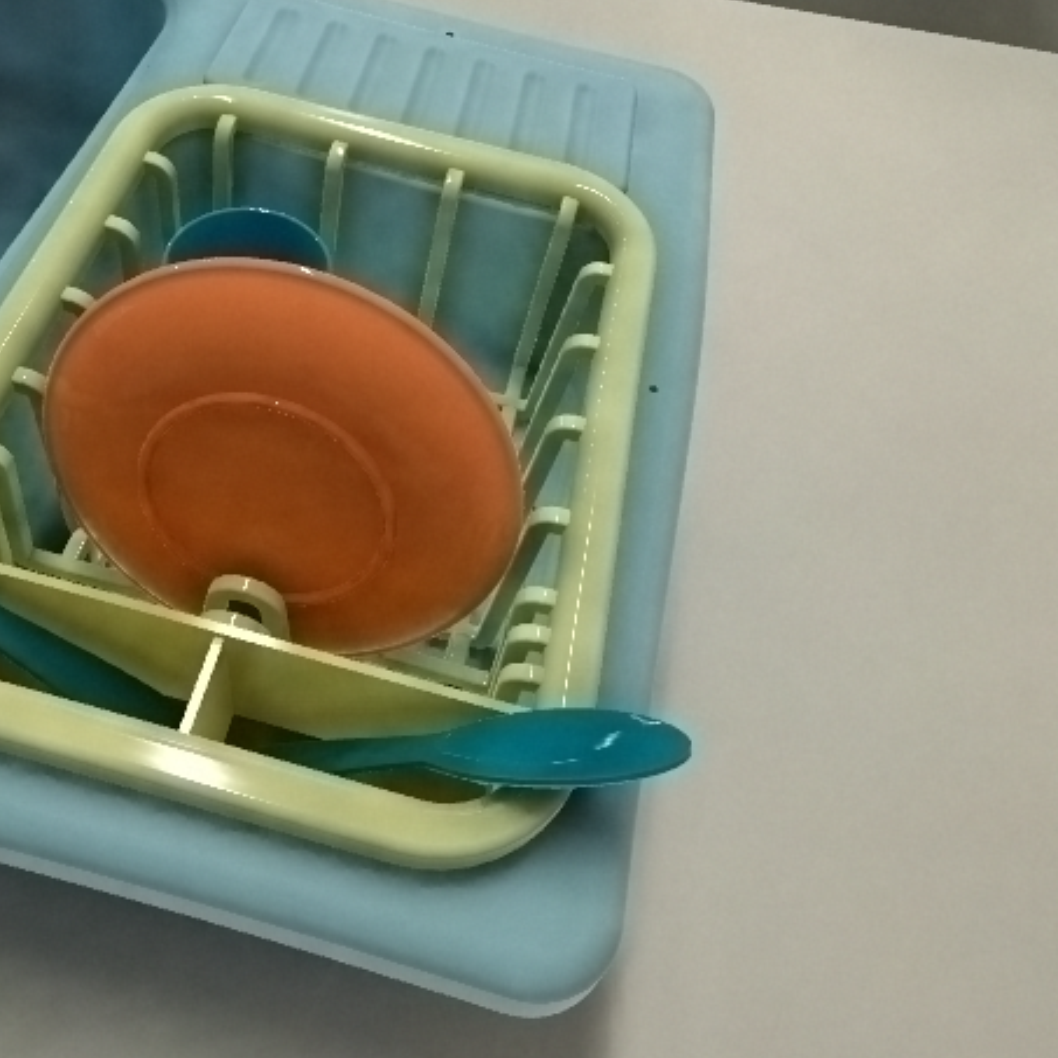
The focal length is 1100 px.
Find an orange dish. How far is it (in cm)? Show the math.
Pixel: (370, 543)
Edge pixels: (46, 384), (522, 518)
Size in the image = √((522 - 46)² + (518 - 384)²) = 495 px
Actual size ≈ 9.7 cm
Distance = focal length · actual size / size in the image = 1100 · 9.7 / 495 = 21.6 cm
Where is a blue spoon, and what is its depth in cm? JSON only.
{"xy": [589, 753], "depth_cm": 18.5}
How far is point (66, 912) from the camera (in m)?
0.264
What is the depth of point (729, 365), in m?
0.399
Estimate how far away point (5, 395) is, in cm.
23.1
